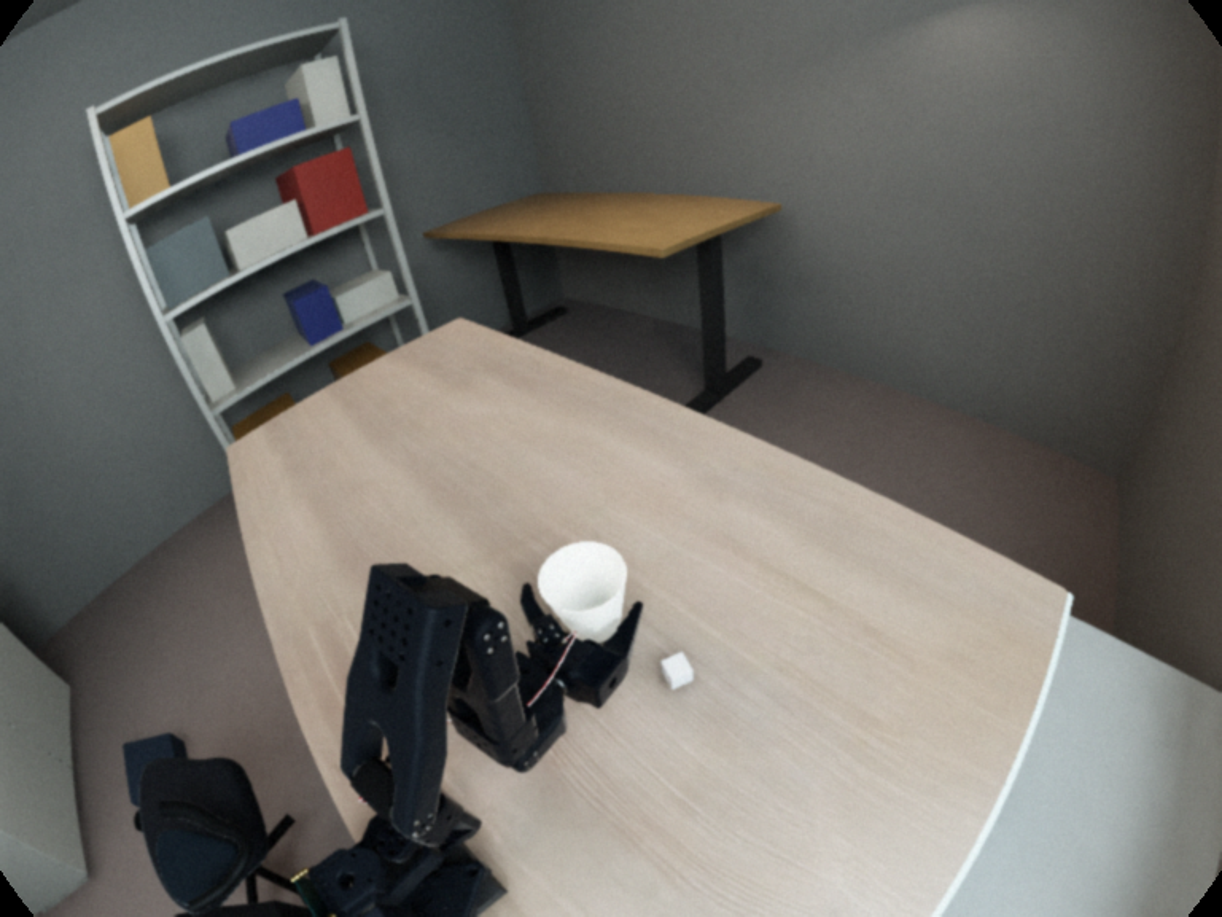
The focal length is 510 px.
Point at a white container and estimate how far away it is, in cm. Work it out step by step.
Position in the image: (599, 588)
Opposite edges: (537, 585), (623, 595)
Size in the image = √((623 − 537)² + (595 − 585)²) = 87 px
Actual size ≈ 7.1 cm
Depth = focal length × actual size / size in the image = 510 × 7.1 / 87 = 41.6 cm
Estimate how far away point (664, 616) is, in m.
0.438
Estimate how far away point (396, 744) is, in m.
0.197
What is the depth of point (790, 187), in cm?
175.2
